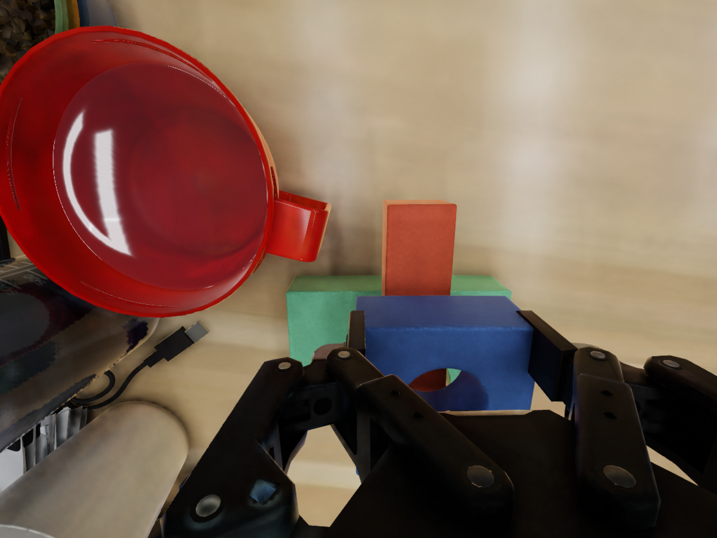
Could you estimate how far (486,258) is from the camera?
26.4cm

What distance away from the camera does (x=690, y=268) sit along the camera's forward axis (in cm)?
26.6

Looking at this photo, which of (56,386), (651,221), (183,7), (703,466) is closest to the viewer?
(703,466)

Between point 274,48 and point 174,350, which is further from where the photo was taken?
point 174,350

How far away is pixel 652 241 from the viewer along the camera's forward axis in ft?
0.855

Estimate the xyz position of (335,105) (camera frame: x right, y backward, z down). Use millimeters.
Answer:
(-16, -236, -111)

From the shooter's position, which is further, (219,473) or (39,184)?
(39,184)

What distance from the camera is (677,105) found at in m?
0.236

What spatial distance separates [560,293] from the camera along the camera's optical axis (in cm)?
27.1

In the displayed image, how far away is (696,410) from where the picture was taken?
4.12 inches

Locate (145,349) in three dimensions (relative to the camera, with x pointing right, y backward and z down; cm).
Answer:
(-17.3, -28.3, 6.5)

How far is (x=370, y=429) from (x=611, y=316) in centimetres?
27.2

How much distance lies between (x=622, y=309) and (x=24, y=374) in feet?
1.243

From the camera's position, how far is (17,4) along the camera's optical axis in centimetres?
19.0

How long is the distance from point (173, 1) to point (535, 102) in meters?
0.244

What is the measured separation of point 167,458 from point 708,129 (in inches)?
18.02

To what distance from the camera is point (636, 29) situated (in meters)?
0.224
